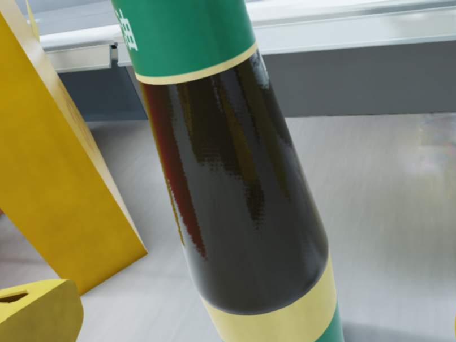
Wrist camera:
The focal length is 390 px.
Q: What left/right and up/down correction puts the dark glass bottle located at (288,315) dead ahead of the jaws, in inches? Round it. Write numbers in words.
A: Right zero inches / down two inches
Q: Looking at the image, is the spot at pixel (218,47) situated on the gripper's left or right?
A: Left
Q: The spot at pixel (252,134): lateral and vertical shift needed to align the TCP, in inches? Round it. Write numbers in words.
A: Left zero inches / up one inch
Q: in gripper frame, up/down to the spot at pixel (218,47), in inches? Round it. Write numbers in words.
A: Up two inches
Q: For this image, determine the depth of the dark glass bottle located at (288,315). (in inches) Round it. Write numbers in words.
A: Six inches
Q: Tell me whether the spot at pixel (224,230) is left or right of the end effector.
A: Left
